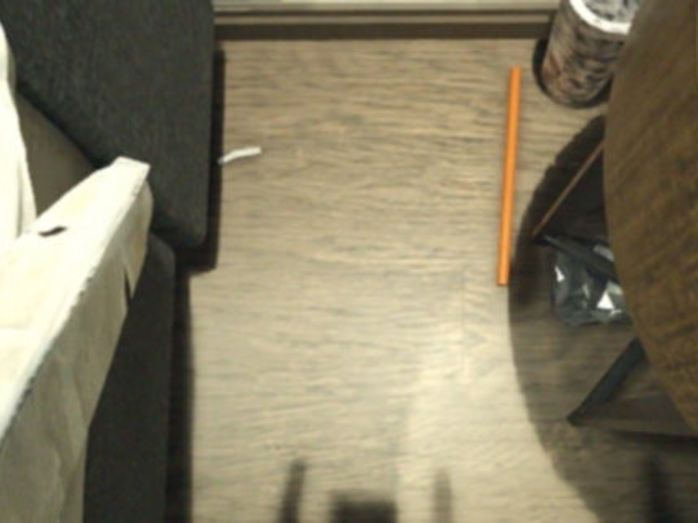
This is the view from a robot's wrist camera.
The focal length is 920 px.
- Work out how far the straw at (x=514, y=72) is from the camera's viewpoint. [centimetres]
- 90.3 cm
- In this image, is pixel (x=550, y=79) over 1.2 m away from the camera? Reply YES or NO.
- NO
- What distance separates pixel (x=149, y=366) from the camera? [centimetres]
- 70.1 cm
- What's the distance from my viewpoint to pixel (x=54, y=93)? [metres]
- 0.436 m
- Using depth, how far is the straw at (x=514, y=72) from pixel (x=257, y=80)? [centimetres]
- 25.5 cm
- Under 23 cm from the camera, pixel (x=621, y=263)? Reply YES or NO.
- NO
